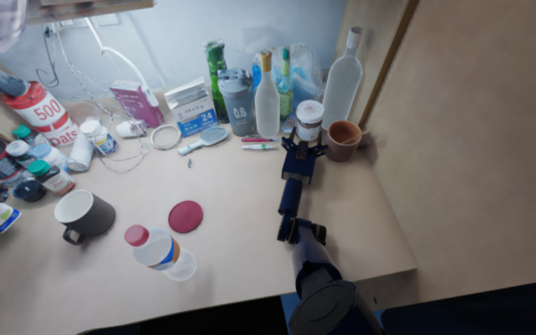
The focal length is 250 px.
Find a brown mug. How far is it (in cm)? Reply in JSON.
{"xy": [337, 155], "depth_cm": 72.0}
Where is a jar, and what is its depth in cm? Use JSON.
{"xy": [302, 130], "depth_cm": 75.8}
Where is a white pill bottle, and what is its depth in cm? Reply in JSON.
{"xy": [111, 145], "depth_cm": 76.6}
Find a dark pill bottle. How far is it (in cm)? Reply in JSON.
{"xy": [51, 180], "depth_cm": 65.9}
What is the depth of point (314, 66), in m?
0.751
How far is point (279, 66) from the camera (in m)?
0.740
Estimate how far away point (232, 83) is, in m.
0.647
